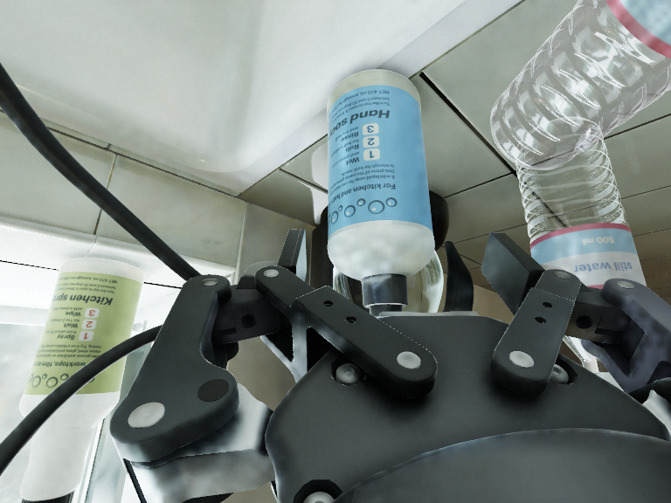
| farther object (pixel (x=403, y=81) | pixel (x=535, y=445)) | Pixel (x=403, y=81). |
| 3D distance between pixel (x=403, y=81) and pixel (x=639, y=155) | 248 mm. |
| pixel (x=639, y=155) distance to camera | 291 mm. |
| distance from camera to pixel (x=23, y=403) | 272 mm. |
| distance between pixel (x=666, y=1) and pixel (x=535, y=445) | 174 mm. |
